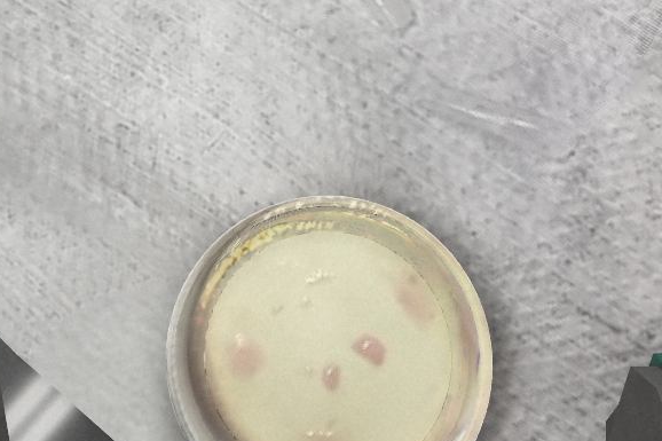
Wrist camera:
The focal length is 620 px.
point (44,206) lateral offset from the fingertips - left 0.06 m
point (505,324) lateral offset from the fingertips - right 0.04 m
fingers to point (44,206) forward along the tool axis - 0.07 m
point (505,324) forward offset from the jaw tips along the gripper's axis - 0.05 m
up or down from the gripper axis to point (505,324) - down
